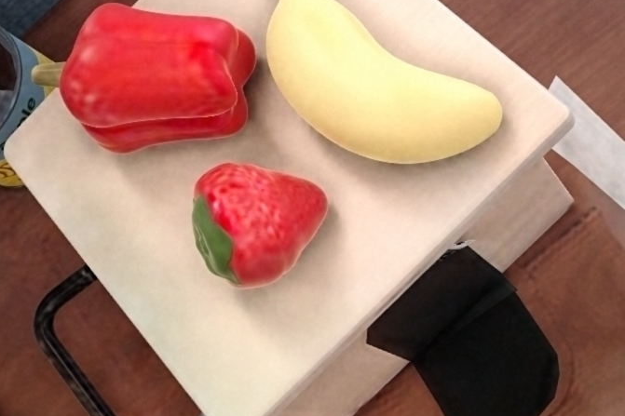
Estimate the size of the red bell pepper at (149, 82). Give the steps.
Physical span ≈ 7.4 cm
Edge pixels: (35, 66), (244, 97)
Span in the image = √((244 − 35)² + (97 − 66)²) = 211 px
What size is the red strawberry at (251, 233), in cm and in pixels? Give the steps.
Physical span ≈ 3.8 cm
Edge pixels: (238, 288), (268, 169)
Span in the image = √((268 − 238)² + (288 − 169)²) = 123 px
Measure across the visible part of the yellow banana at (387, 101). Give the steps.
Physical span ≈ 7.6 cm
Edge pixels: (269, 25), (463, 150)
Span in the image = √((463 − 269)² + (150 − 25)²) = 231 px
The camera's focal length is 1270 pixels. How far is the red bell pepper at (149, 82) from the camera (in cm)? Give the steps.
Distance from the camera = focal length × physical span / span in the image = 1270 × 7.4 / 211 = 44.5 cm
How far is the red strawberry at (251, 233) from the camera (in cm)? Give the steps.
Distance from the camera = focal length × physical span / span in the image = 1270 × 3.8 / 123 = 39.2 cm
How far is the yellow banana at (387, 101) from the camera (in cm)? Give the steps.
Distance from the camera = focal length × physical span / span in the image = 1270 × 7.6 / 231 = 41.8 cm
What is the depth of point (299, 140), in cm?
42.7
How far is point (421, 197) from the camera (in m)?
0.405
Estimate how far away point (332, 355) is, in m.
0.407
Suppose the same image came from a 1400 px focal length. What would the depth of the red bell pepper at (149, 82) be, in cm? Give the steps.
Distance from the camera = focal length × physical span / span in the image = 1400 × 7.4 / 211 = 49.1 cm
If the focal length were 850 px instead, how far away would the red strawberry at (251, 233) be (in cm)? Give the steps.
Distance from the camera = focal length × physical span / span in the image = 850 × 3.8 / 123 = 26.3 cm
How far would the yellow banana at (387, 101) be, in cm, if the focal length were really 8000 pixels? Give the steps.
Distance from the camera = focal length × physical span / span in the image = 8000 × 7.6 / 231 = 263.2 cm
